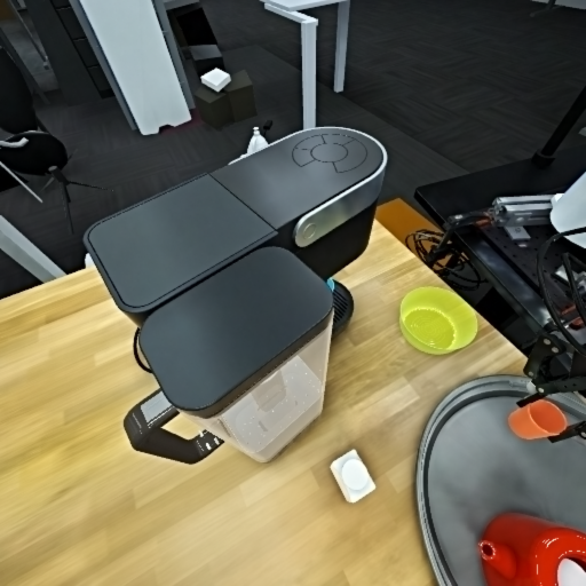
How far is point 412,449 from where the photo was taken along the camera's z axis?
0.400 metres

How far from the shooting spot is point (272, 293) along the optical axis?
0.191 meters

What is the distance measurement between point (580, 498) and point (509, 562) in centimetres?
16.7

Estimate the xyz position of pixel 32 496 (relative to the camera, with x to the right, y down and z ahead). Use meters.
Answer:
(-0.361, 0.281, 0.392)

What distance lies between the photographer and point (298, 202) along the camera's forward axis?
24.6cm

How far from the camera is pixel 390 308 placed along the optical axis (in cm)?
53.5

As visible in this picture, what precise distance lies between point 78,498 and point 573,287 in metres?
0.618

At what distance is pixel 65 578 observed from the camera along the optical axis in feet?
1.121

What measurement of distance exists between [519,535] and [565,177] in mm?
813

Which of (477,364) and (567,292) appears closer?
(477,364)

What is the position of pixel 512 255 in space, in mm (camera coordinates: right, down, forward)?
(436, -74, 563)

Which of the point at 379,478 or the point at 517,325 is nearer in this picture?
the point at 379,478

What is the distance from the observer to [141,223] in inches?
9.48

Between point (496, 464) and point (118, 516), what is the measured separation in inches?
20.03

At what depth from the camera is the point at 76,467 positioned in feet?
1.344

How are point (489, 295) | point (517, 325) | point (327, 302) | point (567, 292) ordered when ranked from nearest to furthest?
point (327, 302) < point (567, 292) < point (489, 295) < point (517, 325)

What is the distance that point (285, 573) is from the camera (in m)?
0.333
